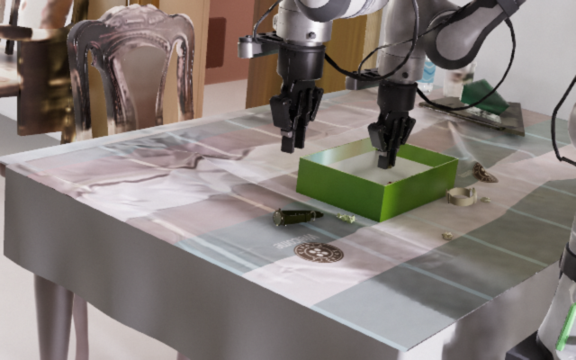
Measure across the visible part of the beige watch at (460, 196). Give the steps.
Real size: about 6.2 cm
Endpoints: (446, 196), (476, 196)
Size in the image = 476 - 446 = 30 px
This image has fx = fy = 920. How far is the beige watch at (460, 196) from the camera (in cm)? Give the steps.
Depth = focal length * real size / size in the image = 920 * 6.2 / 30 = 190.1 cm
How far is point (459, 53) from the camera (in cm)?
164.1
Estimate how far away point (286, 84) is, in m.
1.47
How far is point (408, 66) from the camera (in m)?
1.75
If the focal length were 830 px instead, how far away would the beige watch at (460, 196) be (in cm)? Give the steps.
Depth = focal length * real size / size in the image = 830 * 6.2 / 30 = 171.5 cm
